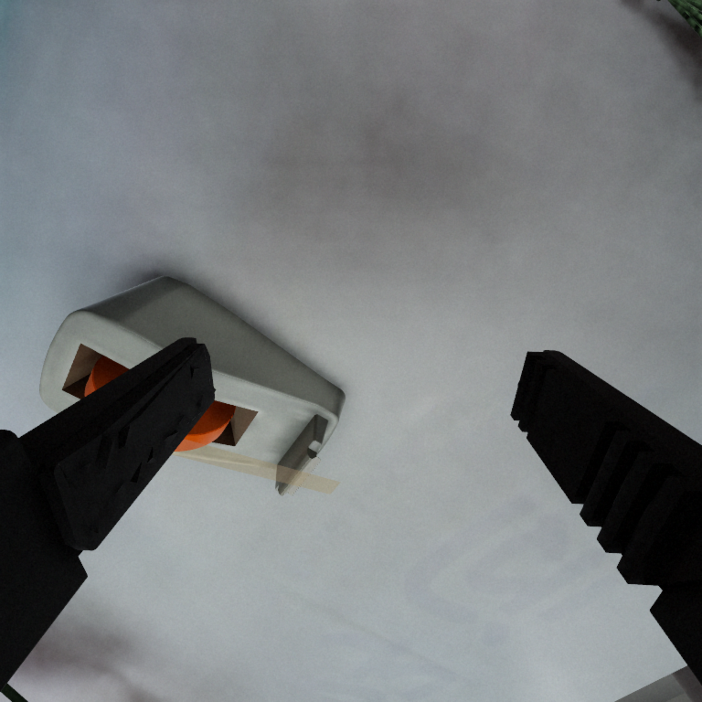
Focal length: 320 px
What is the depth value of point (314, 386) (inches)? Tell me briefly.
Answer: Somewhere near 6.5 inches.
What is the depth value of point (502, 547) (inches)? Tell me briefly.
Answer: Somewhere near 9.0 inches.
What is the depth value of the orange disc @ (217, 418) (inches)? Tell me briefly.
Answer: Somewhere near 5.4 inches.
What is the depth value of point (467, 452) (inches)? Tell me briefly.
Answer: Somewhere near 7.7 inches.
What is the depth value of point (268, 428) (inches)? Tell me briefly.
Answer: Somewhere near 6.0 inches.
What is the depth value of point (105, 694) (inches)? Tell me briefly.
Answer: Somewhere near 11.8 inches.
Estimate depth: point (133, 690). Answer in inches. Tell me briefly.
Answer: Roughly 11.7 inches from the viewpoint.
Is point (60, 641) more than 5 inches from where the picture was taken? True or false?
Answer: true
